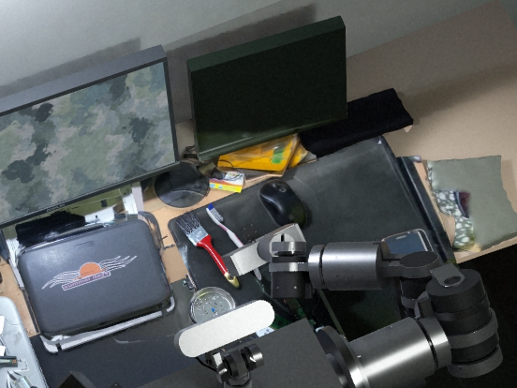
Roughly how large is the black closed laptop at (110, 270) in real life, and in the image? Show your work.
Real size ~ 26.8 cm
Opposite edges: (28, 298), (159, 254)
Size in pixels = sqrt((159 - 28)**2 + (298 - 254)**2) = 138 px
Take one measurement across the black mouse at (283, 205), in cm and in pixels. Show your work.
Real size ~ 6.7 cm
Opposite edges: (269, 215), (297, 196)
Size in pixels = sqrt((297 - 269)**2 + (215 - 196)**2) = 34 px
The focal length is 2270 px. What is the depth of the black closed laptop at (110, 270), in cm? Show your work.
Distance from the camera = focal length * real size / size in pixels = 2270 * 26.8 / 138 = 440.8 cm
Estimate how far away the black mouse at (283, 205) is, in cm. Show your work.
Distance from the camera = focal length * real size / size in pixels = 2270 * 6.7 / 34 = 447.3 cm
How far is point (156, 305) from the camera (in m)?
4.382
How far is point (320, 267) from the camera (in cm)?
413.2
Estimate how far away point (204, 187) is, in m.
4.544
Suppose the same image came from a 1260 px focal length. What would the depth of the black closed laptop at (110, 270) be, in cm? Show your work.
Distance from the camera = focal length * real size / size in pixels = 1260 * 26.8 / 138 = 244.7 cm
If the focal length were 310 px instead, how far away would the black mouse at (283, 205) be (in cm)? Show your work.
Distance from the camera = focal length * real size / size in pixels = 310 * 6.7 / 34 = 61.1 cm
